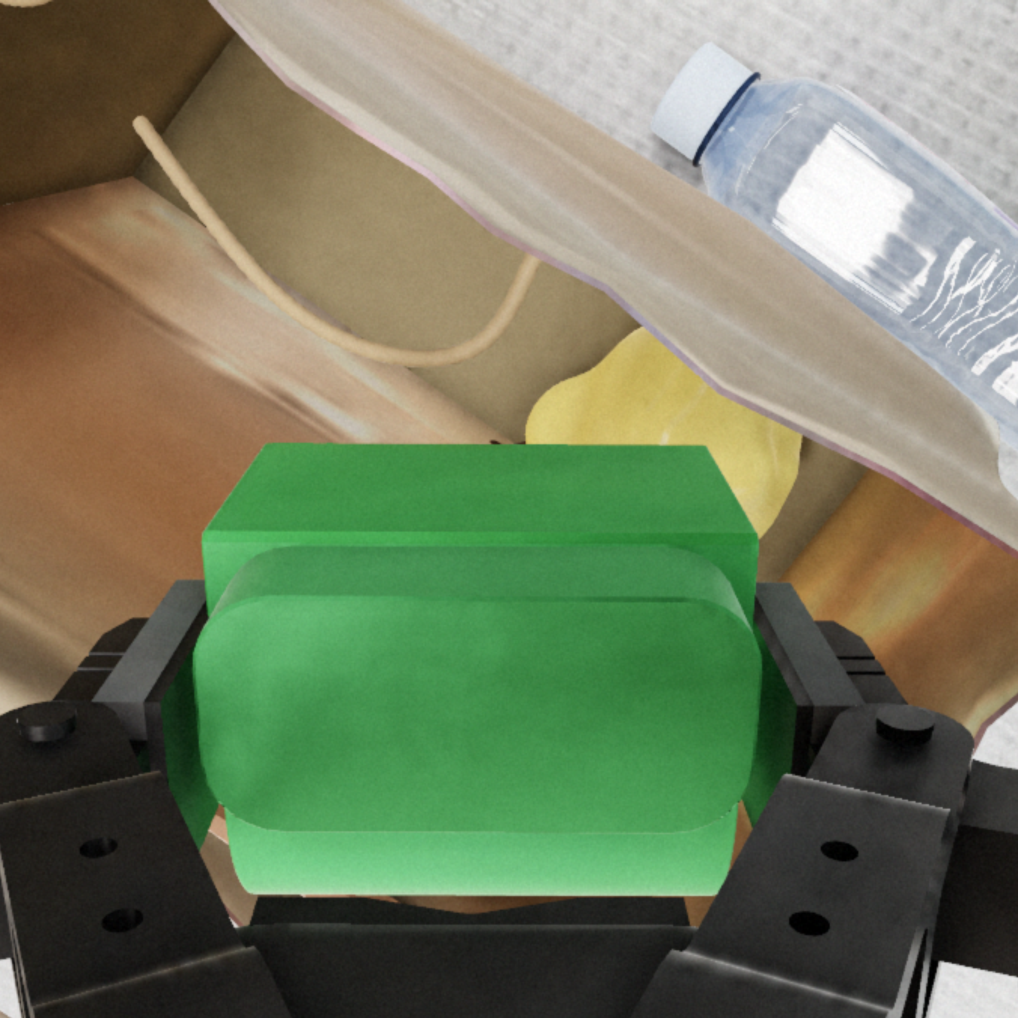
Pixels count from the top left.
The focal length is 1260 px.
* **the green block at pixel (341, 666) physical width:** 0.057 m
